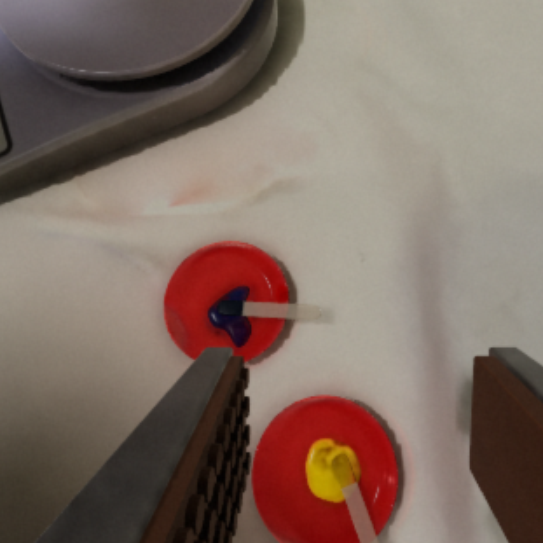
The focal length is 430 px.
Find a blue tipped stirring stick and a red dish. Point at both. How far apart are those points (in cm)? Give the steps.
Blue tipped stirring stick: at (278, 309), depth ≈ 20.2 cm
Red dish: at (313, 435), depth ≈ 19.1 cm
Offset in the image plane ≈ 5.6 cm
Depth offset = 20.2 - 19.1 = 1.1 cm
Distance = √(offset in the image plane² + depth offset²) = √(5.6² + 1.1²) = 5.7 cm
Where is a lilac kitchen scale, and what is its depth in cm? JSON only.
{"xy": [171, 13], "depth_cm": 22.0}
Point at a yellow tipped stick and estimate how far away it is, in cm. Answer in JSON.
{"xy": [358, 514], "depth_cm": 17.6}
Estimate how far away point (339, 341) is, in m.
0.206
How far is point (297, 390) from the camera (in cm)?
19.9
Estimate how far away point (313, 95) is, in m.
0.251
